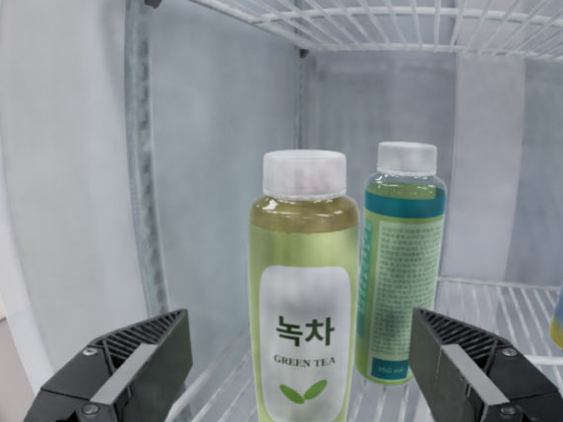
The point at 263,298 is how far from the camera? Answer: I'd estimate 7.1 inches.
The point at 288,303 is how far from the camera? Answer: I'd estimate 6.8 inches.
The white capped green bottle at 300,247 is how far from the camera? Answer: I'd estimate 6.5 inches.
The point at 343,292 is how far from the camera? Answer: I'd estimate 6.9 inches.
